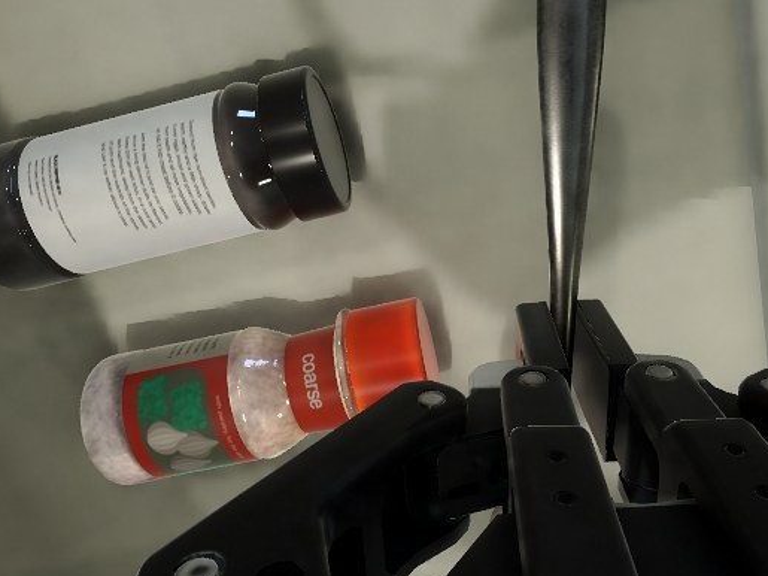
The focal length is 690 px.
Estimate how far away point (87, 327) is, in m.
0.253
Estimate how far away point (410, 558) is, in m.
0.113
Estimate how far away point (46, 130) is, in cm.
22.6
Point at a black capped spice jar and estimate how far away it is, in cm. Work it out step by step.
Position in the image: (221, 155)
Endpoints: (98, 122), (134, 261)
Size in the image = sqrt((134 - 98)^2 + (261 - 122)^2) = 144 px
Actual size: about 4.1 cm
Depth = focal length * actual size / size in the image = 690 * 4.1 / 144 = 19.6 cm
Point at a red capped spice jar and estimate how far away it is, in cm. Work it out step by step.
Position in the image: (185, 385)
Endpoints: (80, 427), (350, 375)
Size in the image = sqrt((350 - 80)^2 + (427 - 375)^2) = 275 px
Actual size: about 8.8 cm
Depth = focal length * actual size / size in the image = 690 * 8.8 / 275 = 22.1 cm
